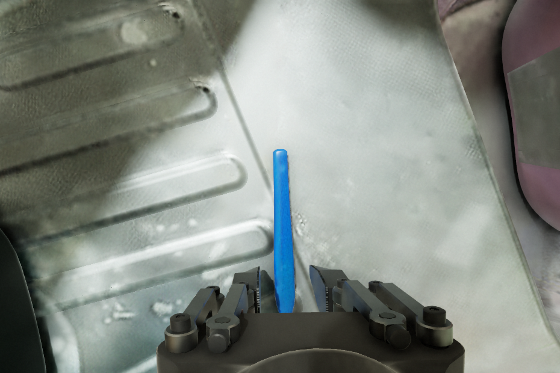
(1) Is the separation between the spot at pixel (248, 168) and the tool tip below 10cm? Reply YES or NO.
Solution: YES
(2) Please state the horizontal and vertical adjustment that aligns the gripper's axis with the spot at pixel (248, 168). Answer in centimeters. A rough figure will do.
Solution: 2cm to the left, then 6cm up
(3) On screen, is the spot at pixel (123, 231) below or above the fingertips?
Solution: Above
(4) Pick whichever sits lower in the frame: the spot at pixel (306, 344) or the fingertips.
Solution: The spot at pixel (306, 344)
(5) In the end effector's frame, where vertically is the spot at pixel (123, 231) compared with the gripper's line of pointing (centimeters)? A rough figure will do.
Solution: 2cm up
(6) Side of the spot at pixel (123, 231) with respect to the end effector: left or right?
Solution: Left
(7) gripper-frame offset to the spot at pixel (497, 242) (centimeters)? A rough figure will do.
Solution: 14cm to the right, then 2cm up, then 1cm forward
